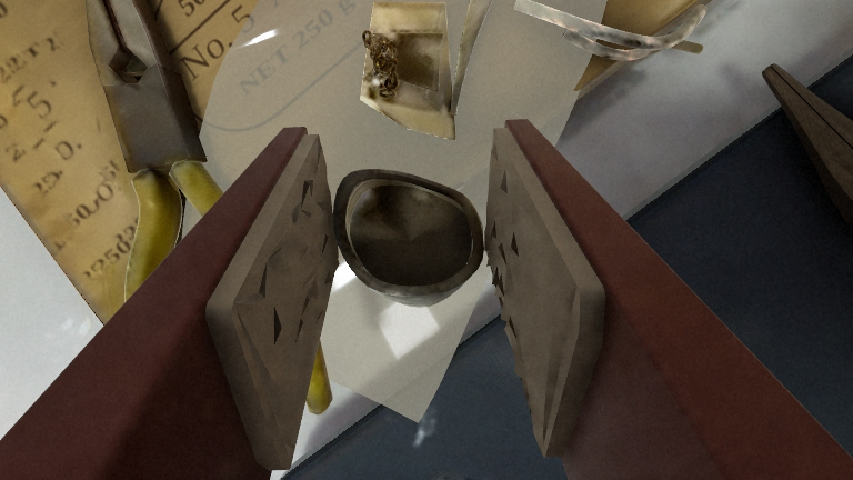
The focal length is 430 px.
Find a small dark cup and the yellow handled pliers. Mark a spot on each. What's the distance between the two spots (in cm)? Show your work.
Small dark cup: pixel (405, 230), depth: about 7.7 cm
Yellow handled pliers: pixel (122, 26), depth: about 12.7 cm
Offset in the image plane: about 10.6 cm
Depth offset = 12.7 - 7.7 = 5.0 cm
Distance = sqrt(offset in the image plane^2 + depth offset^2) = sqrt(10.6^2 + 5.0^2) = 11.7 cm
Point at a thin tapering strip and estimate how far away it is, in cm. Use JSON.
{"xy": [474, 8], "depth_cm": 11.6}
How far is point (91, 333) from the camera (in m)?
0.193
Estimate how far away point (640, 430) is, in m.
0.028
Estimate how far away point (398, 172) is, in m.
0.066
